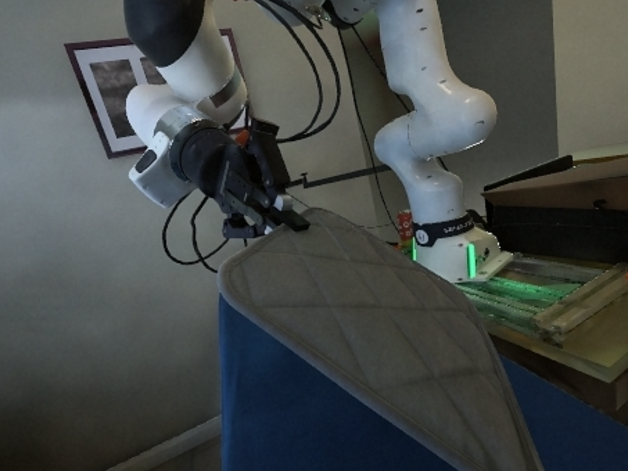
**Please tell me whether point [470, 330] or point [570, 324] is farther from the camera.**
Point [570, 324]

**Camera-to-point [322, 387] range?**
Approximately 31.9 centimetres

**Which one's further back, point [147, 298] or point [147, 132]?**
Point [147, 298]

**what is distance of point [527, 310] to the camera**
Approximately 49.4 centimetres

**I'd like the distance from the camera to point [305, 108].**
Approximately 128.9 centimetres

